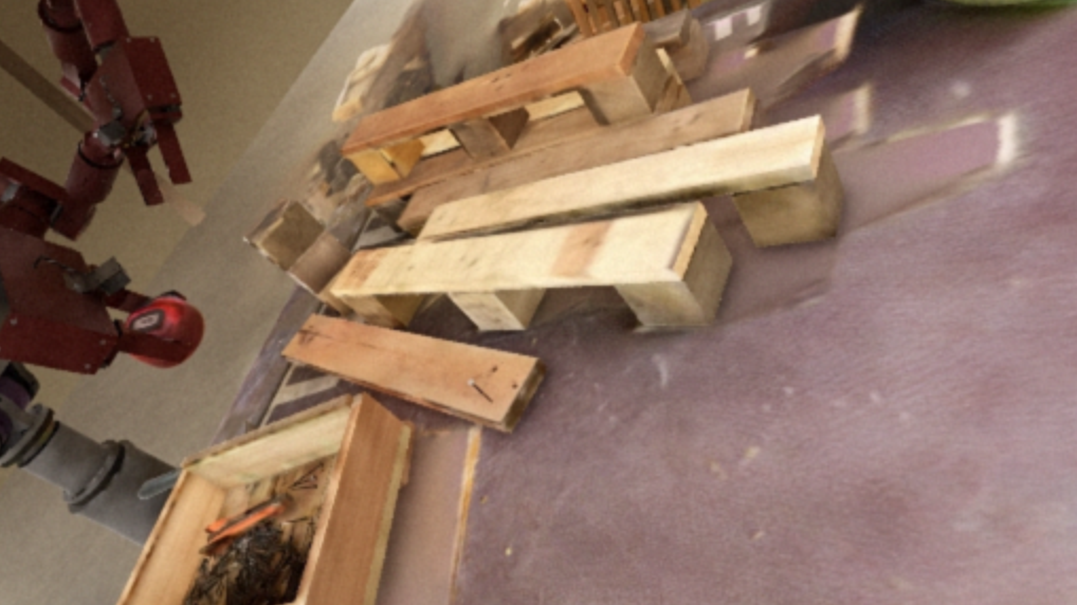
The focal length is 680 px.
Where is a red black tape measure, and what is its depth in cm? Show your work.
Location: (144, 316)
Endpoints: (142, 303), (200, 340)
Apparent span = sqrt((200 - 142)**2 + (340 - 303)**2) = 69 px
Real span ~ 7.3 cm
Depth = focal length * real span / apparent span = 680 * 7.3 / 69 = 71.9 cm
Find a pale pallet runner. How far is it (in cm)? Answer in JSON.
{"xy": [783, 197], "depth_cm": 64.3}
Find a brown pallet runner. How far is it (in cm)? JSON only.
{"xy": [568, 130], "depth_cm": 94.2}
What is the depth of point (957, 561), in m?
0.437
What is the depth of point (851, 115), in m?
0.763
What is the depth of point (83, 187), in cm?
126.3
